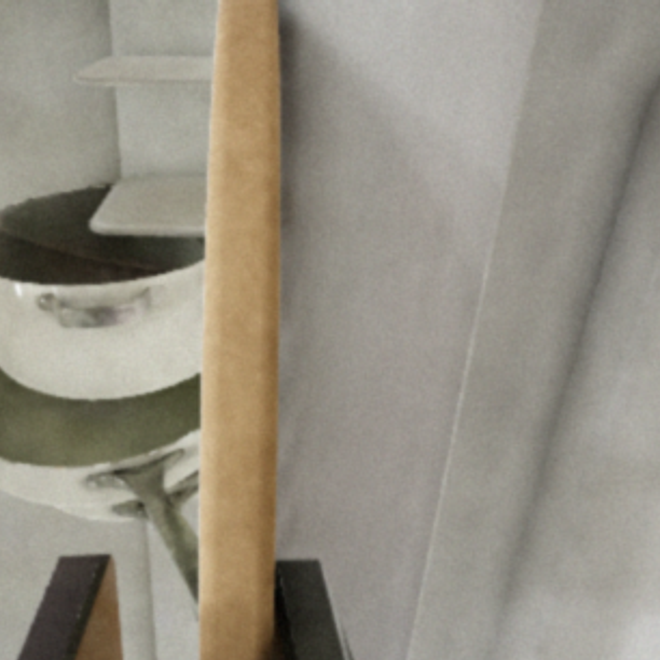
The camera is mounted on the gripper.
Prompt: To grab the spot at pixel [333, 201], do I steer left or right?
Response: right

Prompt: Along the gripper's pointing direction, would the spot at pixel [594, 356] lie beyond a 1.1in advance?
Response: yes

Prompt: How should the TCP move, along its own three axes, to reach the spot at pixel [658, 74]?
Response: 3.6in to the right, 3.0in up, 2.6in forward

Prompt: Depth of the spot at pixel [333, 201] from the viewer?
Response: 4.1in

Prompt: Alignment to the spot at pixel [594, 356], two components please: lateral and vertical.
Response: 3.6in to the right, 0.5in up

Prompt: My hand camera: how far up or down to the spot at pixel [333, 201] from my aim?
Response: 2.1in up

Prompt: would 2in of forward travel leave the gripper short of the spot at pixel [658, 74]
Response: yes

